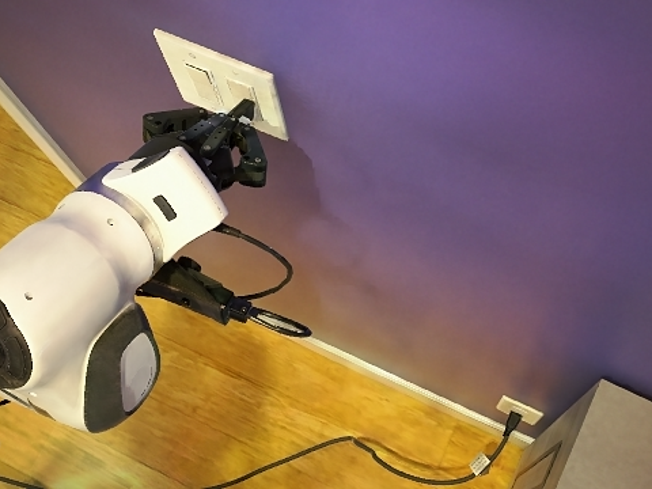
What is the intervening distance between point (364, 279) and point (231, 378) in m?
0.782

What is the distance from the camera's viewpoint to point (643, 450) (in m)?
1.045

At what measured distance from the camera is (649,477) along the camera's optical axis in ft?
3.387

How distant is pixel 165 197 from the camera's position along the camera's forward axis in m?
0.605

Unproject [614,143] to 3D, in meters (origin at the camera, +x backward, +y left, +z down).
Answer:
(-0.595, -0.212, -0.074)

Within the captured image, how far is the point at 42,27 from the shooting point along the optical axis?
908 millimetres

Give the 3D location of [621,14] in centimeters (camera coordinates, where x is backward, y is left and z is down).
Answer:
(-47.3, -17.2, -13.4)

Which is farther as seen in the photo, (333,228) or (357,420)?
(357,420)

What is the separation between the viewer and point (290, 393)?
1876 millimetres

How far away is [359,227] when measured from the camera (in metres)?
1.020

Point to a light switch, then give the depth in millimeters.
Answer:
(197, 75), 807 millimeters

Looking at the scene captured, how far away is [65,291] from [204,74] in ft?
1.049

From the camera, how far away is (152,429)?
73.88 inches

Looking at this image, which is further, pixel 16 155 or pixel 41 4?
pixel 16 155

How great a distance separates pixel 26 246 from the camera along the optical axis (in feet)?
1.829

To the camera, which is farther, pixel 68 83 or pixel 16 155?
pixel 16 155

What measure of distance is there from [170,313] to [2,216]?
528 mm

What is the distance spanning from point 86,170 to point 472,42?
976 mm
